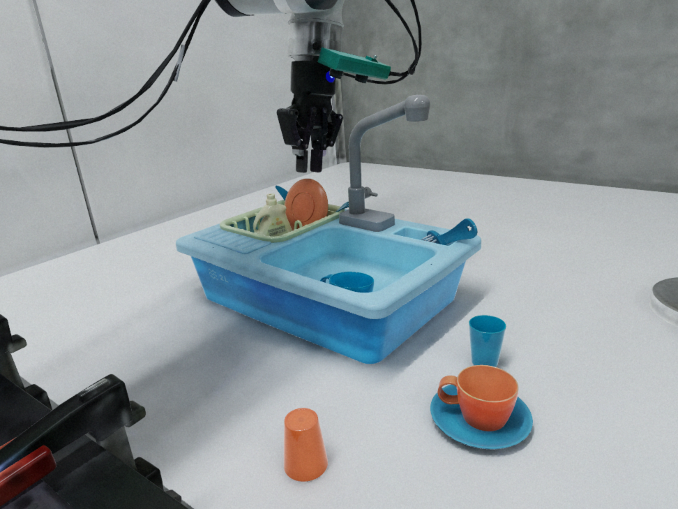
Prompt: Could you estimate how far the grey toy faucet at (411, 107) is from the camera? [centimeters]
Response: Approximately 64.6cm

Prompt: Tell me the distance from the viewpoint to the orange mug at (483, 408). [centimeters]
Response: Approximately 45.9cm

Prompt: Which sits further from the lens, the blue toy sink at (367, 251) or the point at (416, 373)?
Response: The blue toy sink at (367, 251)

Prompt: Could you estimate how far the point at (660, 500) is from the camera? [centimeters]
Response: Approximately 40.0cm

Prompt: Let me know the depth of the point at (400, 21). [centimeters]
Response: Approximately 144.5cm

